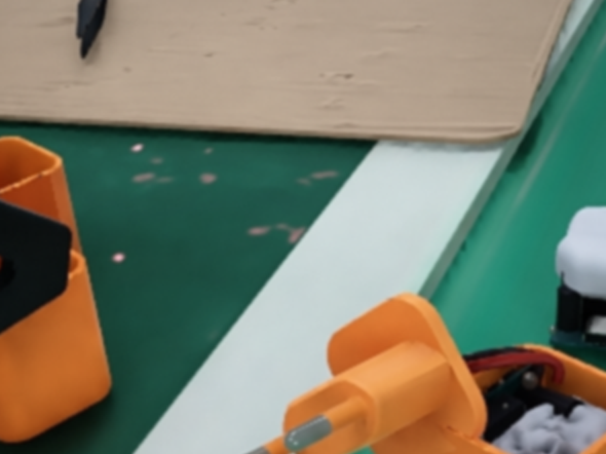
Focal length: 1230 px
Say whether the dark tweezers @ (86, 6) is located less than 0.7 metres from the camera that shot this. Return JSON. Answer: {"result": true}
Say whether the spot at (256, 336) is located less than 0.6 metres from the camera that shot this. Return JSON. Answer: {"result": true}
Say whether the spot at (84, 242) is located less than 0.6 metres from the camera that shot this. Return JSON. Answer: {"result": true}
